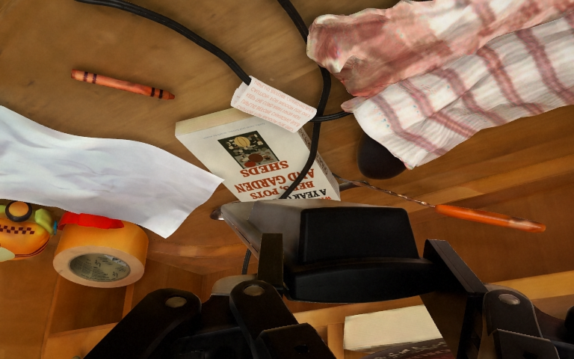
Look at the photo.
Looking at this photo, what's the depth of the spot at pixel [262, 123]? Use inches.
16.2
Is the orange crayon near [104, 82] at a shallower depth than the spot at pixel [158, 230]?
yes
Which lies at the greater depth: the spot at pixel [433, 317] or the black cable near [286, 116]?
black cable near [286, 116]
depth from camera for the spot at pixel [392, 137]
Use inches.
15.7
Estimate how far the spot at pixel [164, 27] lies from the orange crayon near [104, 82] in the physical scene. Use inches.
3.1
What depth does the camera see the spot at pixel [134, 322] at? Use inches.
4.0
Work out how far the spot at pixel [164, 27] is from the camera's viewpoint. Use inches.
13.1
